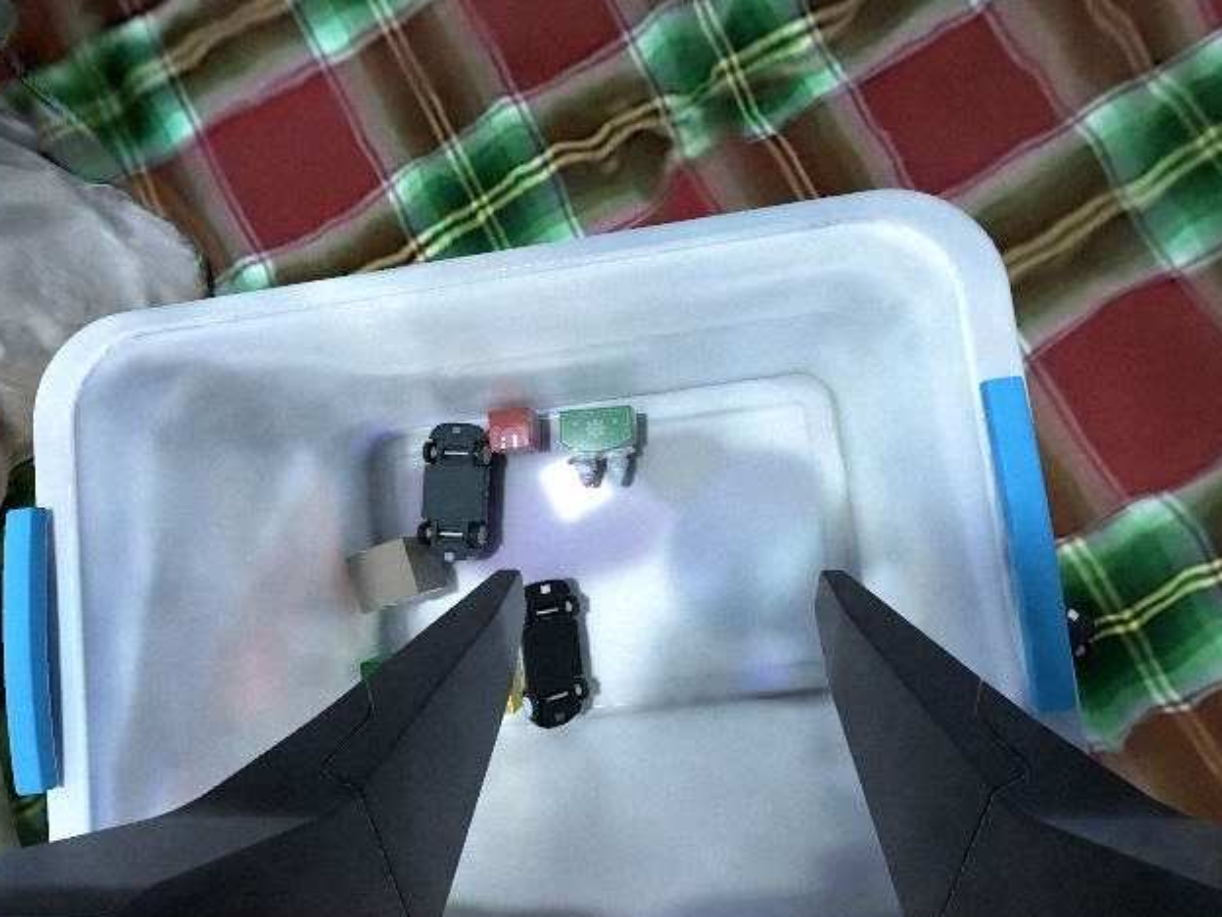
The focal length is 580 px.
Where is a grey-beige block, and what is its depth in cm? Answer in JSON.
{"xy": [404, 575], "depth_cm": 24.5}
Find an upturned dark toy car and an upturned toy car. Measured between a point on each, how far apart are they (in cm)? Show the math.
Upturned dark toy car: pixel (469, 445), depth ≈ 25.7 cm
Upturned toy car: pixel (559, 635), depth ≈ 24.9 cm
Gap in the image plane ≈ 9.1 cm
Depth gap = 25.7 - 24.9 = 0.8 cm
Straight-line distance = sqrt(gap in the image plane^2 + depth gap^2) = sqrt(9.1^2 + 0.8^2) = 9.1 cm
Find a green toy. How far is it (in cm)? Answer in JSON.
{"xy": [580, 432], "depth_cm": 25.2}
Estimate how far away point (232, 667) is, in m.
0.20
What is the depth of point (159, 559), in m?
0.18
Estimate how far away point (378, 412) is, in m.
0.25
